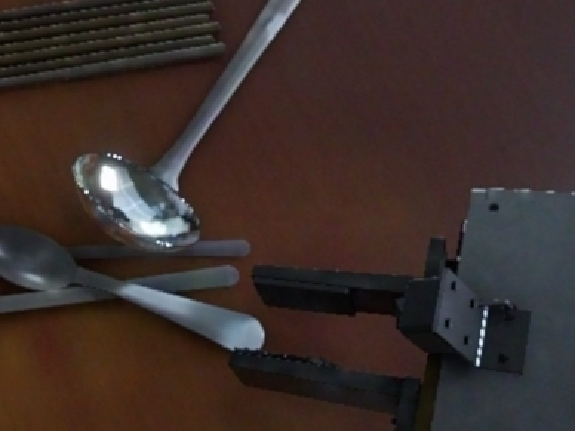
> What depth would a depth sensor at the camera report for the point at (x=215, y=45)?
Roughly 19.6 inches.
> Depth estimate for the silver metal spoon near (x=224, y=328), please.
Maybe 17.1 inches.
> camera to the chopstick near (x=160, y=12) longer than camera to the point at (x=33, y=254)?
Yes
